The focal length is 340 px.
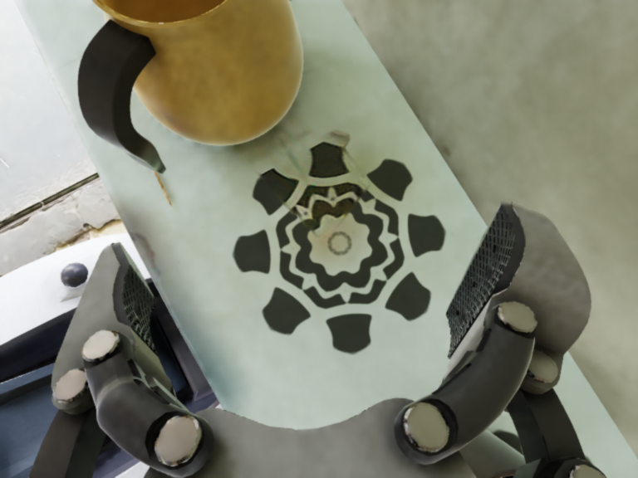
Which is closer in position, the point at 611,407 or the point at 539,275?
the point at 539,275

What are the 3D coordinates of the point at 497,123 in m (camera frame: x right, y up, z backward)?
(0.111, 0.072, -0.209)

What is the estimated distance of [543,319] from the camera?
80mm

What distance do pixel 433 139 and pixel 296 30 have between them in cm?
13.9

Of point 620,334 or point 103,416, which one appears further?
point 620,334

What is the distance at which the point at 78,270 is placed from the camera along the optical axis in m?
0.63

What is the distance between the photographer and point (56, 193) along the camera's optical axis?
1061 mm

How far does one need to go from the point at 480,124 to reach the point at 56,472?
256mm

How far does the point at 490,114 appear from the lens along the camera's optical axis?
0.689 ft

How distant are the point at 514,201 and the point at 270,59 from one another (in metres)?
0.19

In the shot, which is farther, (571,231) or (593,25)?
(571,231)

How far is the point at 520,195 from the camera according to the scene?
0.22 m

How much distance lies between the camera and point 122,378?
71mm

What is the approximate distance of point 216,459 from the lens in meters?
0.06

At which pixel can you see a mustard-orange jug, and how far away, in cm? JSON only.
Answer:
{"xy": [218, 77], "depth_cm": 19.8}

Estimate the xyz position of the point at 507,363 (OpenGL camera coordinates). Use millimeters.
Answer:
(37, -25, -66)

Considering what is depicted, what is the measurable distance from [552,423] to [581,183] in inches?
5.82

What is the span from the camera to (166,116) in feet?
0.75
